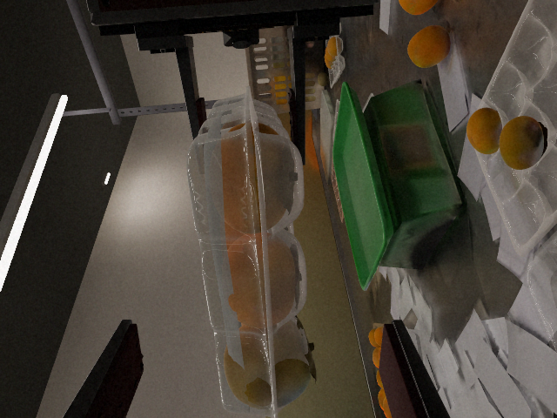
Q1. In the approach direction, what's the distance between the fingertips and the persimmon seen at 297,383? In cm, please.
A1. About 4.7 centimeters.

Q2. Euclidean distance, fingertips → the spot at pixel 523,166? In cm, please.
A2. About 33.8 centimeters.

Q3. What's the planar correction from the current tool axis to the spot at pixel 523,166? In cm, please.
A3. Right 22.3 centimeters / down 1.4 centimeters.

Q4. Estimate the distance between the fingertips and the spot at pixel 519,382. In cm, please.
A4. About 44.7 centimeters.

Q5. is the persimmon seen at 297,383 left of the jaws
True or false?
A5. False.

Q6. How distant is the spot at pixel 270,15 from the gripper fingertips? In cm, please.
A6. About 17.6 centimeters.

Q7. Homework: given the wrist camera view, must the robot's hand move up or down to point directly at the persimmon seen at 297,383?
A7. Down.

